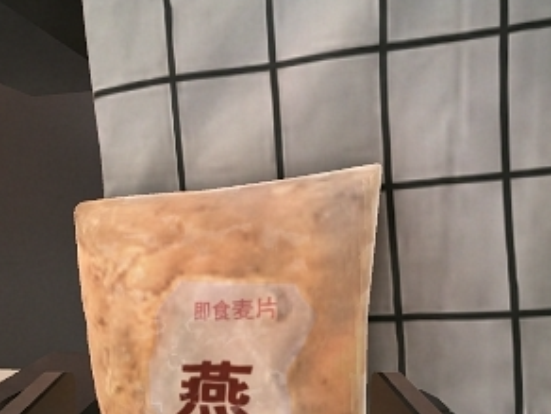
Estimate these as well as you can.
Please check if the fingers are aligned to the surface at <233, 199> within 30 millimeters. no
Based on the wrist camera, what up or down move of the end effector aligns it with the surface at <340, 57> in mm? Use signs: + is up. 109
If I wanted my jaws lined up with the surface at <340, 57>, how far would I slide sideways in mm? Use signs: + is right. 41
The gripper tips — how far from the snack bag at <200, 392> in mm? 13
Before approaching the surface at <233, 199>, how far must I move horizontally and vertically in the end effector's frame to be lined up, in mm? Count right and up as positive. (3, 59)
